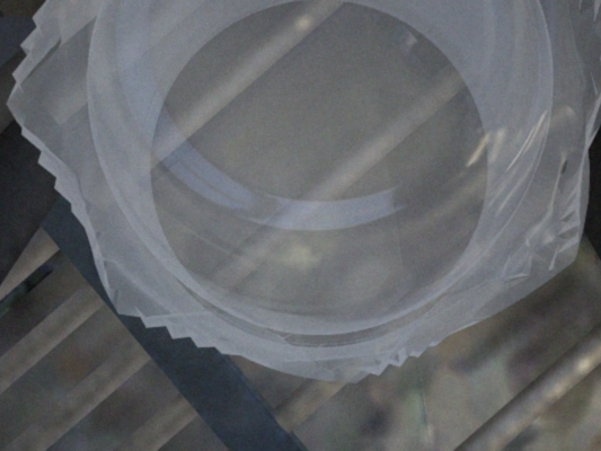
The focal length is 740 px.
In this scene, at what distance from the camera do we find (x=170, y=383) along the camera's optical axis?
0.304 meters

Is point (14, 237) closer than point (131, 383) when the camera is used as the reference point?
Yes

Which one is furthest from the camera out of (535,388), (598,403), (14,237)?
(598,403)

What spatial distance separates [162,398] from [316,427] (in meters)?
0.064

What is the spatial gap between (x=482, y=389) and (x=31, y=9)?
0.226 metres

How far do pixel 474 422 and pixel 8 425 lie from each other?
19.0 centimetres

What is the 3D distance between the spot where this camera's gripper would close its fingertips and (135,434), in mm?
110

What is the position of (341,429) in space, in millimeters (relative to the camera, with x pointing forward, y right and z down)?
(305, 17, 83)

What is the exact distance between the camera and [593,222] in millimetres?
92

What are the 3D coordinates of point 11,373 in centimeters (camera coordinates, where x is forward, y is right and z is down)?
(18.2, -7.1, 3.6)

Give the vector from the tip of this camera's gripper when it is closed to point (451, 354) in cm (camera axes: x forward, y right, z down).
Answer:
(19.5, 5.9, 7.4)

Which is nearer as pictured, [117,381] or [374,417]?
[117,381]

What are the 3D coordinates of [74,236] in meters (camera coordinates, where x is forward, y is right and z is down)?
(0.182, -0.055, 0.003)

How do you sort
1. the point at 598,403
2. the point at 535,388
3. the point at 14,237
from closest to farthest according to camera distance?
the point at 14,237 < the point at 535,388 < the point at 598,403

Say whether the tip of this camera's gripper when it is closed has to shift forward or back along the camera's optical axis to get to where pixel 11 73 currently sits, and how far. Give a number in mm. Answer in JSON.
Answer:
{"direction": "back", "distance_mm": 27}

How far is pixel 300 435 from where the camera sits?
0.305 metres

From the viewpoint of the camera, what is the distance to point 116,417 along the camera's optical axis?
0.303m

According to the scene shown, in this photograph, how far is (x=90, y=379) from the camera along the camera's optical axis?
181 millimetres

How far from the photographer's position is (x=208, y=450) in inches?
11.97

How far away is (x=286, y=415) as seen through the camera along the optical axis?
0.179 m

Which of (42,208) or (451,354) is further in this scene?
(451,354)

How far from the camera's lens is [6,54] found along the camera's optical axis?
83 mm

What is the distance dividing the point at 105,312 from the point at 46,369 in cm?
3.3

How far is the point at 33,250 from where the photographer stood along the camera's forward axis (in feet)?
0.600

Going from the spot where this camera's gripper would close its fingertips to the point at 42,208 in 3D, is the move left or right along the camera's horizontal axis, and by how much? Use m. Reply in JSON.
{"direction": "left", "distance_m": 0.035}

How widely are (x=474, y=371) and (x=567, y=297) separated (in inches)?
1.88

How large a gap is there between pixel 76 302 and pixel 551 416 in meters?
0.205
